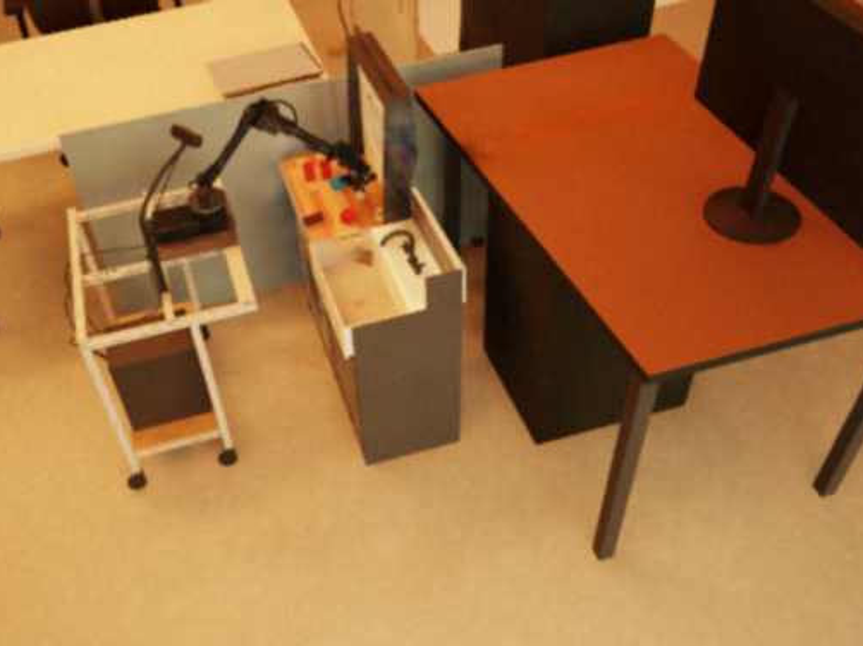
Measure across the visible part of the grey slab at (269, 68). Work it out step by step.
Real span ≈ 30.5 cm
Opposite edges: (214, 81), (314, 59)
Span in pixels = √((314 − 214)² + (81 − 59)²) = 102 px
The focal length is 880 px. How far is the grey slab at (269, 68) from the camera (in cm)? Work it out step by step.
Depth = focal length × real span ÷ span in pixels = 880 × 30.5 ÷ 102 = 263.1 cm
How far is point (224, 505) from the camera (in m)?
2.395
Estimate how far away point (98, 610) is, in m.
2.210
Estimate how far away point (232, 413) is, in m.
2.625
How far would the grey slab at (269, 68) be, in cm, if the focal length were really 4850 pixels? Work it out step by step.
Depth = focal length × real span ÷ span in pixels = 4850 × 30.5 ÷ 102 = 1450.2 cm
